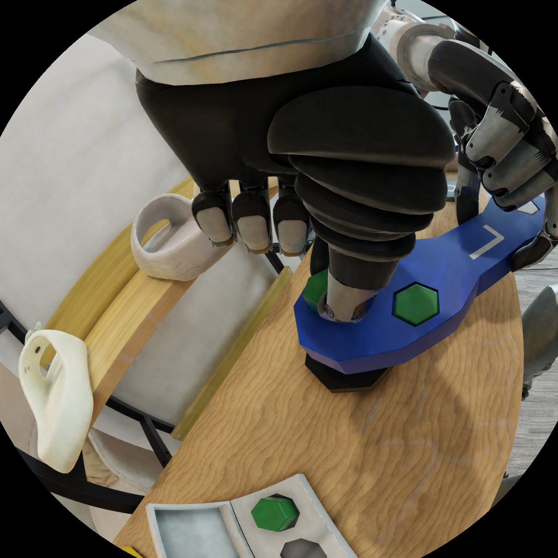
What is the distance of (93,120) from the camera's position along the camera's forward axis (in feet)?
0.829

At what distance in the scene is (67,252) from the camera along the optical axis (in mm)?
274

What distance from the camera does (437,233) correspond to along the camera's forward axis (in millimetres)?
185

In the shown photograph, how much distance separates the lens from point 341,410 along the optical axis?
4.85 inches

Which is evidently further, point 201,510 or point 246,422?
point 246,422

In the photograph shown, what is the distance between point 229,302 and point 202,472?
1.560 feet

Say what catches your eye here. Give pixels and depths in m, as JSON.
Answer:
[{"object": "green plug", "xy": [277, 510], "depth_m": 0.069}, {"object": "greyish-pink slipper", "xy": [161, 257], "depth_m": 0.155}, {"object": "cream slipper", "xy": [68, 379], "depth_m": 0.102}]

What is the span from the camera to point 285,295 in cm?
23.8

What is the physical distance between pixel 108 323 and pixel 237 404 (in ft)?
0.703

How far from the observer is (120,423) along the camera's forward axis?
33.8 centimetres

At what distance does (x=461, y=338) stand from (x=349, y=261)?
0.132m

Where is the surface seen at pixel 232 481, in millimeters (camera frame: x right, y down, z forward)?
(-36, 154, 109)

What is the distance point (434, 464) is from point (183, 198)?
0.341 metres

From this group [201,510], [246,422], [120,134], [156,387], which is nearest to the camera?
[201,510]

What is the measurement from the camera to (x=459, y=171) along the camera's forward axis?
0.312ft

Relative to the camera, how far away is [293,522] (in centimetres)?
6.8

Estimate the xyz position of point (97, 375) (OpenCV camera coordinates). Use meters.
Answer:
(-0.174, 0.092, 0.140)

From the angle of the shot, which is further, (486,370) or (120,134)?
(120,134)
